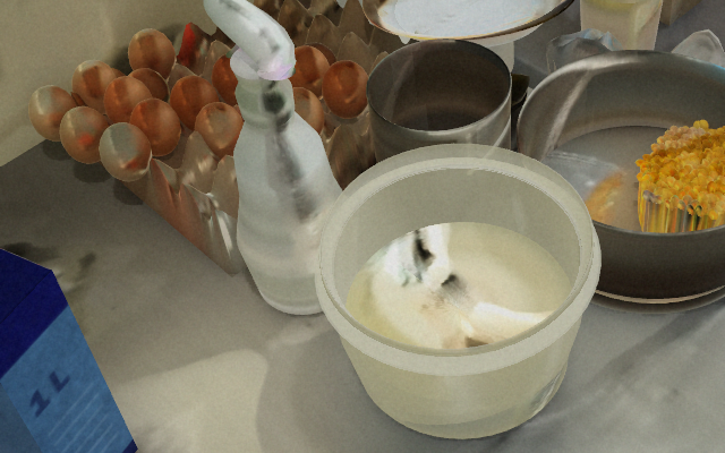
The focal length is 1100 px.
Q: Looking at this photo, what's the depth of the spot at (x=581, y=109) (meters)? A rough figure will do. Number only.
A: 0.89
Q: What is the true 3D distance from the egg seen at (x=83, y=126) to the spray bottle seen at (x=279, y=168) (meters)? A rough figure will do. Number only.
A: 0.25
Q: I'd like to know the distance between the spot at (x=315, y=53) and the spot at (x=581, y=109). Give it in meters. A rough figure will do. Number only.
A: 0.23
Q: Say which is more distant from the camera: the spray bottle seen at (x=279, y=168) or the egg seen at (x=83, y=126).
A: egg
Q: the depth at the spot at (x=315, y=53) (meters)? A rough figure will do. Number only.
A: 0.93
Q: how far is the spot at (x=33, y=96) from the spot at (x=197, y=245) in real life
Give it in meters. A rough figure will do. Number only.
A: 0.20
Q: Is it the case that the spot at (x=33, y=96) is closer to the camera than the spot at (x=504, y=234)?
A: No.
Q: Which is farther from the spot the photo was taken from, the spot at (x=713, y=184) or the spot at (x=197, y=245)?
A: spot at (x=197, y=245)
